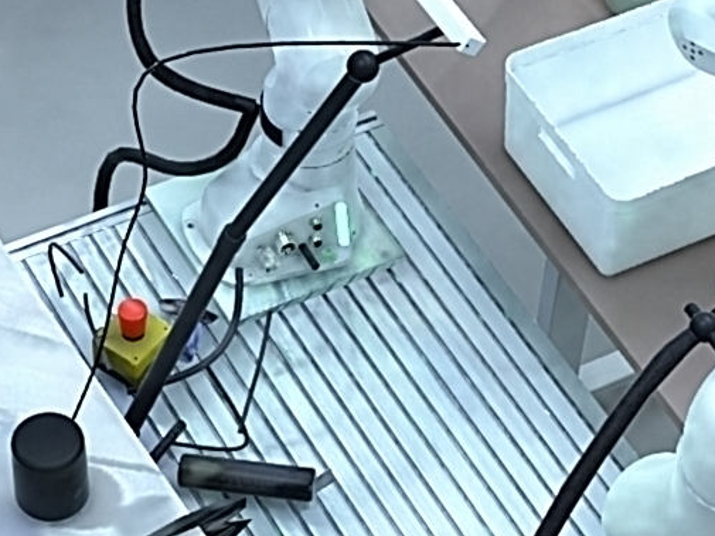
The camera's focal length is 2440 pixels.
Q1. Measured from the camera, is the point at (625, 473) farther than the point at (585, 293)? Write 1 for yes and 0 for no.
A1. 0

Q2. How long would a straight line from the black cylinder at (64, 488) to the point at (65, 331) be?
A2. I get 0.39 m.

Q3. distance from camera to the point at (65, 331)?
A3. Depth: 2.89 m.

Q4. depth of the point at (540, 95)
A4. Close to 2.88 m.

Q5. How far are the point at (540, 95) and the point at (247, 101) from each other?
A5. Approximately 0.34 m.

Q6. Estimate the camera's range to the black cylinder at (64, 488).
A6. Estimated at 2.54 m.

